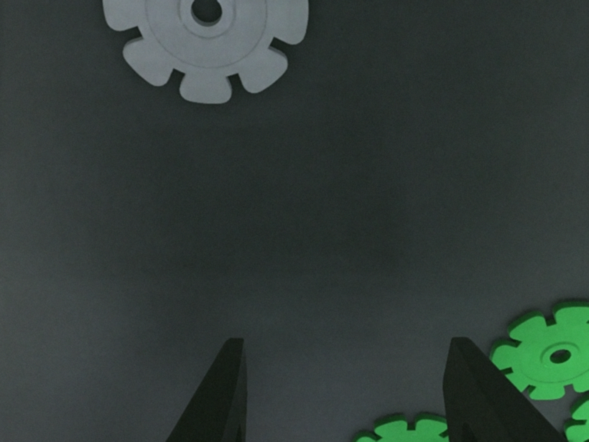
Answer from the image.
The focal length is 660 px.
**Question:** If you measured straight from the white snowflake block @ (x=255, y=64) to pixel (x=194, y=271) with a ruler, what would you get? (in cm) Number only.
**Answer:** 5.0

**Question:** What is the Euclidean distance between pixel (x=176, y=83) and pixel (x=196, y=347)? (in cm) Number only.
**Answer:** 6.7

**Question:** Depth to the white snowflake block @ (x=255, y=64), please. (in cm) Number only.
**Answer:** 11.0

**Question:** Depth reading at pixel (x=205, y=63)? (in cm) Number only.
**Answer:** 11.0

